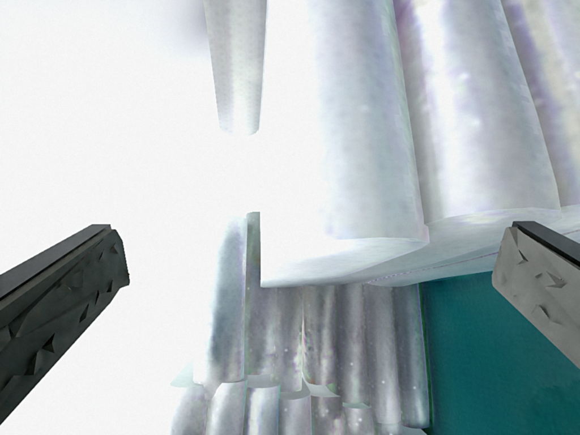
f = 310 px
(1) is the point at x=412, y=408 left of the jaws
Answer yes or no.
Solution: no
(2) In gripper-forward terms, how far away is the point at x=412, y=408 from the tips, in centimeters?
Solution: 19.9 centimeters
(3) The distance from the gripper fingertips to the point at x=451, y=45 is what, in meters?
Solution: 0.093 meters
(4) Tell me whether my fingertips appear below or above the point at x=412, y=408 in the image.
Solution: above
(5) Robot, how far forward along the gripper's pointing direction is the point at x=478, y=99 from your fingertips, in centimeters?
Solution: 4.3 centimeters
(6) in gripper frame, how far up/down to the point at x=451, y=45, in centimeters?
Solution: 5.0 centimeters up
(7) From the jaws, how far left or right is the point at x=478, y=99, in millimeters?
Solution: 54 millimeters right
